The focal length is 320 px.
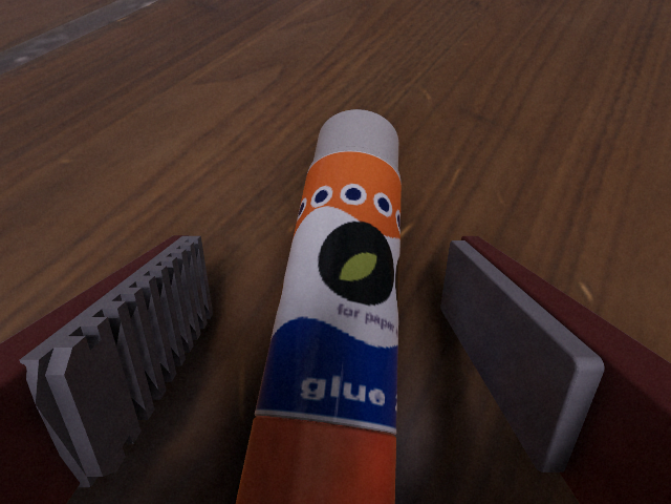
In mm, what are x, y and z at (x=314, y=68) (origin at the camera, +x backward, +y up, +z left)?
(-146, 83, 10)

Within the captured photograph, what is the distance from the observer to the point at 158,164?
0.375ft

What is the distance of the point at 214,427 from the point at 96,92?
14.2cm

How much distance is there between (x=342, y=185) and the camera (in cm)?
7.5

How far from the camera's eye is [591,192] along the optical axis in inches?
4.35

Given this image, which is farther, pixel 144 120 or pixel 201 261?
pixel 144 120

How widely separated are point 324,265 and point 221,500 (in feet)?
0.174

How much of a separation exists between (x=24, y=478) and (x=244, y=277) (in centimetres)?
6.2

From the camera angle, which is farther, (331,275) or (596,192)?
(596,192)

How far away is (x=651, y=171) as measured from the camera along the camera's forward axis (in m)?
0.116

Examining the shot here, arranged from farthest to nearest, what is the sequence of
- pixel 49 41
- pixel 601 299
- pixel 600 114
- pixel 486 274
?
pixel 49 41 → pixel 600 114 → pixel 601 299 → pixel 486 274

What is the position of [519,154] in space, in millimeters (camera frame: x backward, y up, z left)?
(-119, 36, -68)

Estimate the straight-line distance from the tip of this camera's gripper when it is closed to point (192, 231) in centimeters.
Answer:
5.0

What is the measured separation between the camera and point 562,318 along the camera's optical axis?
1.66 inches

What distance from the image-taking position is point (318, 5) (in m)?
0.176

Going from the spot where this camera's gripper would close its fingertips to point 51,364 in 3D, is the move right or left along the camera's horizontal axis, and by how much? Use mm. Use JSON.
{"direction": "left", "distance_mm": 28}

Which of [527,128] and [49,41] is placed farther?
[49,41]

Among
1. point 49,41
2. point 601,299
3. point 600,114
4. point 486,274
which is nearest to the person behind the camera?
point 486,274

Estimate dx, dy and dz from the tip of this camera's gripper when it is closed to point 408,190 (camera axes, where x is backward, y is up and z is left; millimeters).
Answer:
(-34, 26, -27)

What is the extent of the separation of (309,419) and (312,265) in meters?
0.028

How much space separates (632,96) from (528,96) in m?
0.045

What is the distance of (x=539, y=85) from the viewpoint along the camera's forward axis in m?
0.141

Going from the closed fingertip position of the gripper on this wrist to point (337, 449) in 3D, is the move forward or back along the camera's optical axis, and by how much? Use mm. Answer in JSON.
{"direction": "back", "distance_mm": 27}

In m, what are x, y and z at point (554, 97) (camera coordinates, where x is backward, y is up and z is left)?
(-0.137, 0.066, -0.093)

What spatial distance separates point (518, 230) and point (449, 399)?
5.8cm

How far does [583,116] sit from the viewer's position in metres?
0.131

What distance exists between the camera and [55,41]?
0.154 m
